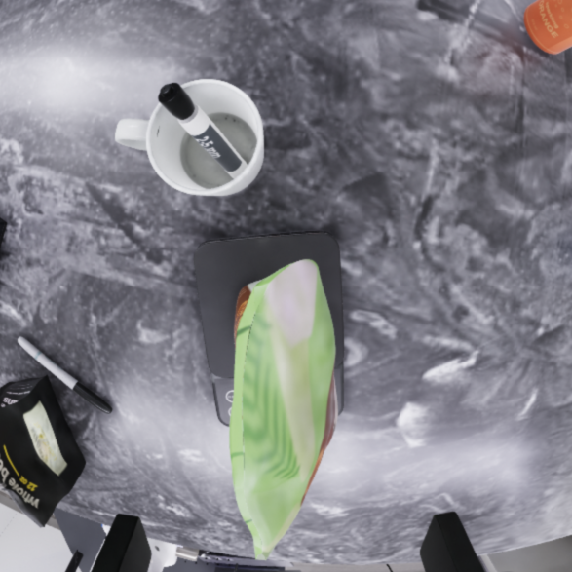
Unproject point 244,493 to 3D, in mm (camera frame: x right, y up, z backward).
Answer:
(-17, -90, -146)

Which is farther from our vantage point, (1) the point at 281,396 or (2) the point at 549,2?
(2) the point at 549,2

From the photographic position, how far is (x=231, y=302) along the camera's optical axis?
330 millimetres

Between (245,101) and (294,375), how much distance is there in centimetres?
18.3

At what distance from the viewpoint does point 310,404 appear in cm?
16.6

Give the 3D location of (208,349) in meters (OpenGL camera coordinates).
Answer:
(-0.071, -0.058, -0.339)

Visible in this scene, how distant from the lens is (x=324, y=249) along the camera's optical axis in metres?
0.32

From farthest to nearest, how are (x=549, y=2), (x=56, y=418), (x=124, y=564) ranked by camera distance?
(x=56, y=418)
(x=549, y=2)
(x=124, y=564)

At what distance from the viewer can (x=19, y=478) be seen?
27.8cm

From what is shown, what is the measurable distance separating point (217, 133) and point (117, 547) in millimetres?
259

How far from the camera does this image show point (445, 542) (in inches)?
3.28

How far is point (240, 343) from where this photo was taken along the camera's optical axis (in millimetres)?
139

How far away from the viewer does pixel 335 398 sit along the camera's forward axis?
0.22 meters

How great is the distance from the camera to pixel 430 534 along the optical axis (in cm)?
9.5

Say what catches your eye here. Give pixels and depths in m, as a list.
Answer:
- orange can (570, 4): 0.219 m
- smaller black packet (30, 425): 0.315 m
- green brown snack bag (290, 441): 0.153 m
- marker (199, 125): 0.241 m

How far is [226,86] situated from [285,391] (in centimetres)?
19.6

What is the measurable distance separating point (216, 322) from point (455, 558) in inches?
11.06

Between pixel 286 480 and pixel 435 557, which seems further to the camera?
pixel 286 480
